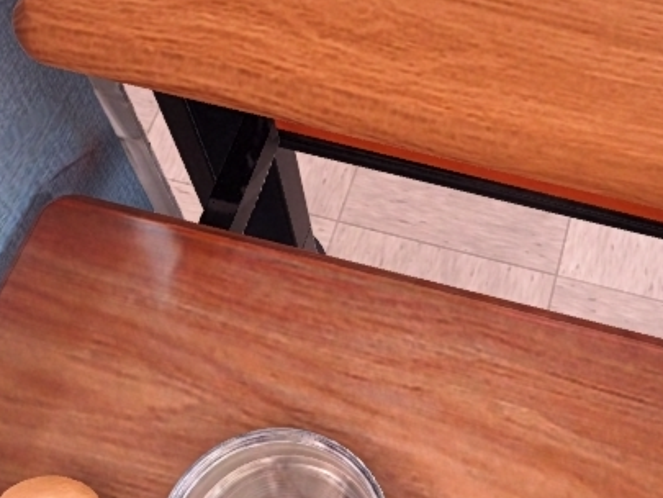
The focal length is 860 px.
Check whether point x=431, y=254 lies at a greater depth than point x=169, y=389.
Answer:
Yes.
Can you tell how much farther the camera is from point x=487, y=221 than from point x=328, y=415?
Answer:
76.1 cm.
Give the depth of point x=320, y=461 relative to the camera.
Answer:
38.9 cm.
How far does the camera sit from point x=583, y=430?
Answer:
39.0 cm.
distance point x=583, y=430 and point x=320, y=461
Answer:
12.5 cm.
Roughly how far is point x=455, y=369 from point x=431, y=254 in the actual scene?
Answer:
74.5 cm.
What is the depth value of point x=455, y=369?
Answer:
41.1 cm.
